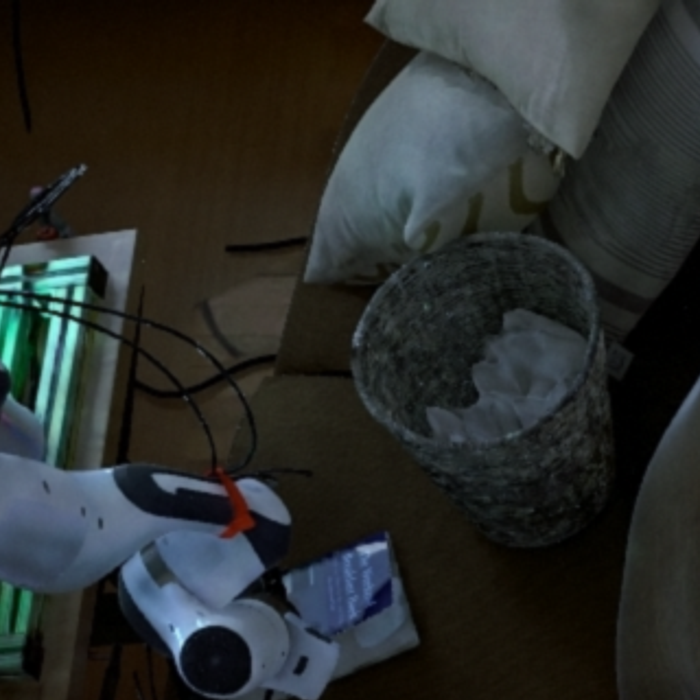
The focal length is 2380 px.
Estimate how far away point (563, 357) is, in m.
2.619
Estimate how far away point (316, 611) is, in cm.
265.5
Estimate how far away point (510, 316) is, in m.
2.647
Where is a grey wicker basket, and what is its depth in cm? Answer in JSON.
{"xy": [523, 471], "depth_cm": 251.0}
